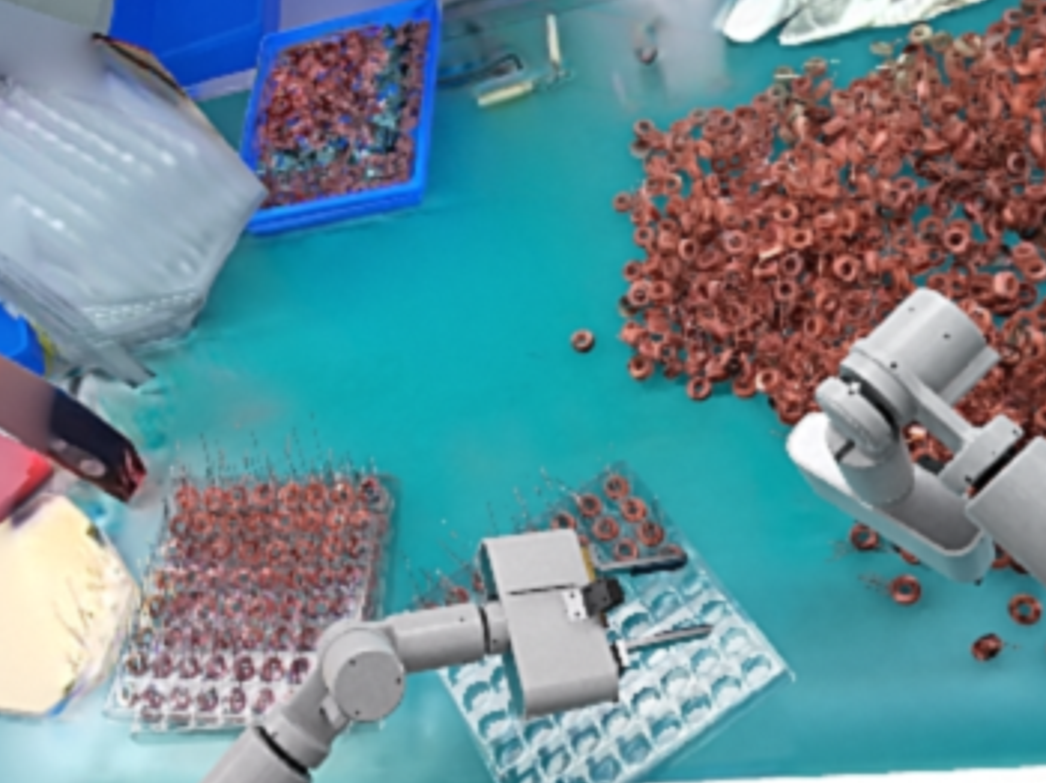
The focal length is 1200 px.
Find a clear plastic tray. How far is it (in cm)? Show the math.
Position in the image: (306, 539)
Edges: (218, 728), (289, 475)
Apparent size = √((289 − 218)² + (728 − 475)²) = 263 px
Actual size ≈ 28.1 cm
Distance = focal length × actual size / apparent size = 1200 × 28.1 / 263 = 128.2 cm
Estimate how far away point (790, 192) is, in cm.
134.6
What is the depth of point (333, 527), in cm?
130.6
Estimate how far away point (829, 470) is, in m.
0.953
